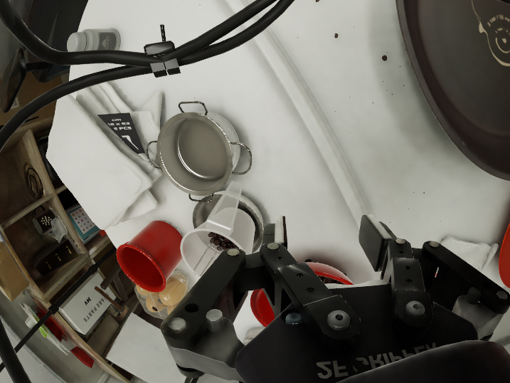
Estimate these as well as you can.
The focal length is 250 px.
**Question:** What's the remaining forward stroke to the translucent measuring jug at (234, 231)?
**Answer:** Roughly 9.2cm

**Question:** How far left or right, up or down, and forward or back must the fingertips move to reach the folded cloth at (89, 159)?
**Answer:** 27.1cm left / 2.8cm up / 10.6cm forward

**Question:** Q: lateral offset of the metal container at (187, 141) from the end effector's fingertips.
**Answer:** 14.0cm left

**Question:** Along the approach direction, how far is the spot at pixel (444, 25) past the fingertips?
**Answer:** Roughly 7.2cm

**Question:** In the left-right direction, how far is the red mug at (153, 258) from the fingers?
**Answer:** 19.6cm left

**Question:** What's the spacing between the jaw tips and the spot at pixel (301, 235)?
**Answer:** Roughly 16.6cm

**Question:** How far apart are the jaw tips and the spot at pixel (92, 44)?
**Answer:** Roughly 33.2cm

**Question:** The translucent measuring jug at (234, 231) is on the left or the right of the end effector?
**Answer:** Left

